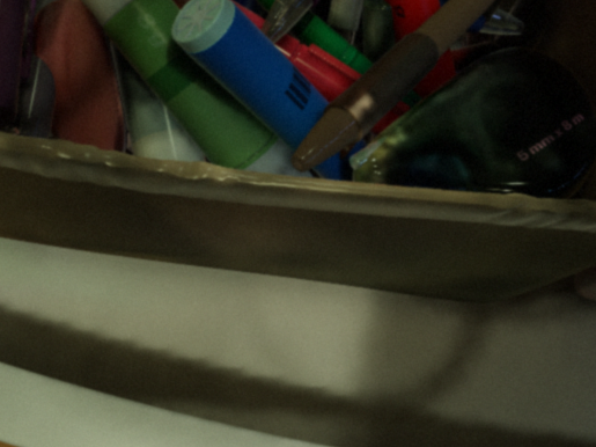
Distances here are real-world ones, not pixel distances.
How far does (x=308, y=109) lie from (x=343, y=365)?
95 mm

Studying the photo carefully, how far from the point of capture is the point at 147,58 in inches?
6.96

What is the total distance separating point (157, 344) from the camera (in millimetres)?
223

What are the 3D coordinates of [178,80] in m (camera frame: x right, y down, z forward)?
(-0.030, -0.036, 0.178)

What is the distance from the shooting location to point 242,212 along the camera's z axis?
0.518ft

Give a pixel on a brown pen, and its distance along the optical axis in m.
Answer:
(431,37), 0.188 m

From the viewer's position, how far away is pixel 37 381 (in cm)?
10.7

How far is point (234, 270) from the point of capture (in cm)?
23.4

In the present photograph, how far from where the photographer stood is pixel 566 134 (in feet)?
0.62

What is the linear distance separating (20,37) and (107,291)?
89 millimetres

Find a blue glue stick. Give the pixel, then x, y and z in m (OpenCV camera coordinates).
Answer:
(258,59), at (-0.009, -0.037, 0.163)

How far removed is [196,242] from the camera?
19.6 centimetres

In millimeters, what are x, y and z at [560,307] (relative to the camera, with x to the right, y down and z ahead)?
(98, 33, 259)

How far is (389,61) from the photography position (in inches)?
7.04
